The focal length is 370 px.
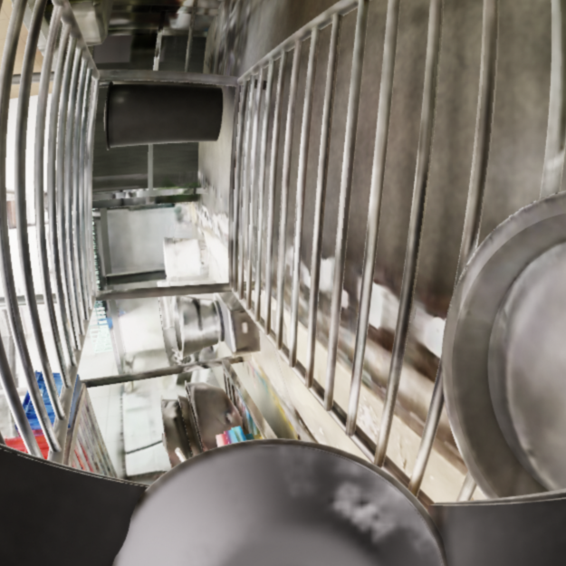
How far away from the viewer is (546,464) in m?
0.220

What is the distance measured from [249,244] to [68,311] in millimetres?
494

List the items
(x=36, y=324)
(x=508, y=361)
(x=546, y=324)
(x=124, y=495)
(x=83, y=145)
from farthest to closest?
(x=83, y=145) → (x=36, y=324) → (x=508, y=361) → (x=546, y=324) → (x=124, y=495)

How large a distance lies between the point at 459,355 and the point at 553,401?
0.091 metres

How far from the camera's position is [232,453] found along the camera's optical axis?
76 millimetres

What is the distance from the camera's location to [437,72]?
0.317 m

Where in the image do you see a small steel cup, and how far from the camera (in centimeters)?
(364,522), 7.0 centimeters

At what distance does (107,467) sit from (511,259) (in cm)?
163.5

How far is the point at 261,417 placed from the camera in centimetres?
106.9

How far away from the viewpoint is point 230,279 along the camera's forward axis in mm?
1222

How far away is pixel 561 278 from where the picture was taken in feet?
0.696

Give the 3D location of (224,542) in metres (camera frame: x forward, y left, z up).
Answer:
(0.078, 0.018, -0.065)

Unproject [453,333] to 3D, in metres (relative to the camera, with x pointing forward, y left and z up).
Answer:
(0.285, -0.141, -0.043)

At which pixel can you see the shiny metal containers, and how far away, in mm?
[193, 330], 1375 mm

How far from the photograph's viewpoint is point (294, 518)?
8.1 cm

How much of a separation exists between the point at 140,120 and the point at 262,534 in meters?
1.875

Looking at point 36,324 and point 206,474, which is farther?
point 36,324

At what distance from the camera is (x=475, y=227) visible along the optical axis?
29.5 cm

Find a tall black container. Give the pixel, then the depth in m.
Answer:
(144, 115), 1.599 m

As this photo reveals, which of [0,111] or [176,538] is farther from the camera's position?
[0,111]
